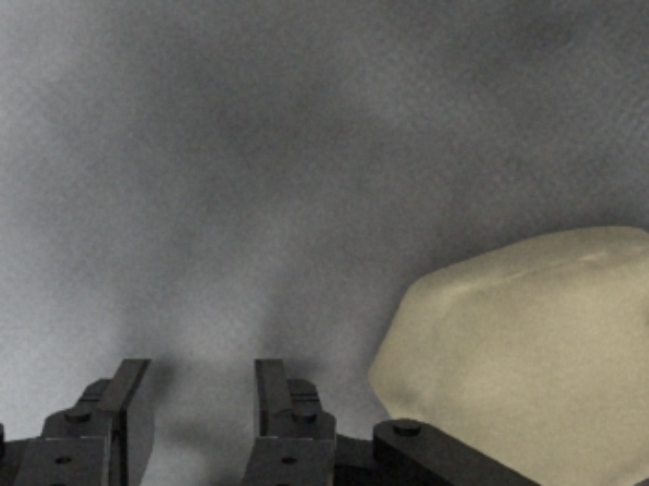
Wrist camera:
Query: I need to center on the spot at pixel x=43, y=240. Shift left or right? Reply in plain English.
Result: Left, as far as I can tell.
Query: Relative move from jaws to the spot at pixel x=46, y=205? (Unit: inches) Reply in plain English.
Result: Approximately 2in to the left, 2in up and 1in forward.
